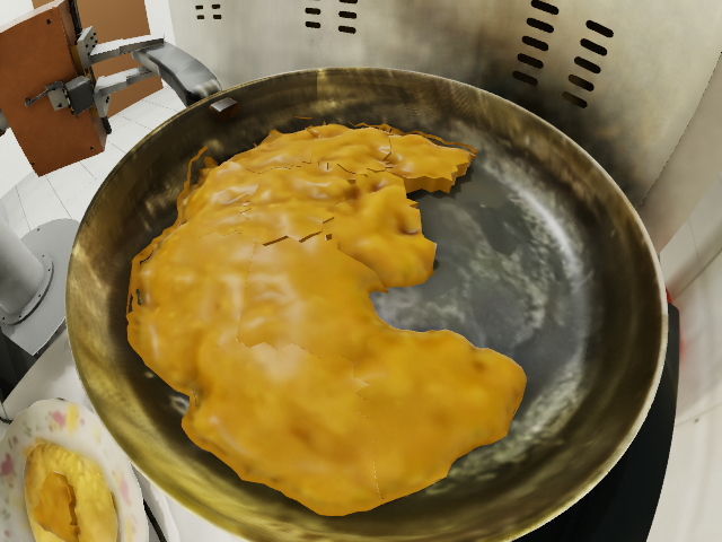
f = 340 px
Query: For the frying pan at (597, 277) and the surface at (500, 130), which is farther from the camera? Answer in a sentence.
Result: My answer is the surface at (500, 130).
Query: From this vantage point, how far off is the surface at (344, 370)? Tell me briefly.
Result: Maybe 120 mm.
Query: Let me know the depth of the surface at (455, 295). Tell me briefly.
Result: Around 154 mm.
